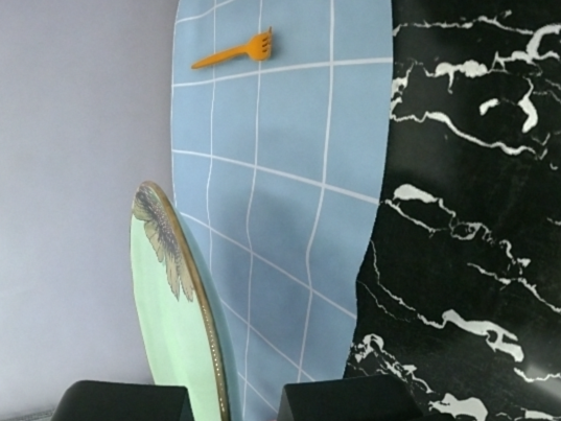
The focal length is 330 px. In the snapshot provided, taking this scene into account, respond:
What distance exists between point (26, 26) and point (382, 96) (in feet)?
1.33

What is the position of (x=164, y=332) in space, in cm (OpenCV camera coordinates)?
(-9.2, 9.7, 23.9)

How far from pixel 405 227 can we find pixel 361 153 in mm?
51

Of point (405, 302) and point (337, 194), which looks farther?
point (337, 194)

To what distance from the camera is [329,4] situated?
7.60 inches

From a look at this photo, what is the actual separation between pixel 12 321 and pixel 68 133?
0.27 m

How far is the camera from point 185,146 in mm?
377

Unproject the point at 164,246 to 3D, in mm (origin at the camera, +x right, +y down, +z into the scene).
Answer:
(-75, 22, 204)

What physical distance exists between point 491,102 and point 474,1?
5.3cm

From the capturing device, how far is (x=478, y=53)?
130 millimetres

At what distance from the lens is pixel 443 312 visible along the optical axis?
16.2cm

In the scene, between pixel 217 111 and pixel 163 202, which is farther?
pixel 217 111

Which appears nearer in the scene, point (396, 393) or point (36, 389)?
point (396, 393)

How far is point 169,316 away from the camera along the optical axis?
22.0cm

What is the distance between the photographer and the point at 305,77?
0.736 ft

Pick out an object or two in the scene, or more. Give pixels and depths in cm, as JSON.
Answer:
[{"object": "orange fork", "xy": [257, 41], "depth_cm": 25.1}, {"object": "light green plate", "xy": [161, 287], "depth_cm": 23.0}]

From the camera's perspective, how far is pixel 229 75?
30.0cm

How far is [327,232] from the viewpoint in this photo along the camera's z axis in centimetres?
22.0
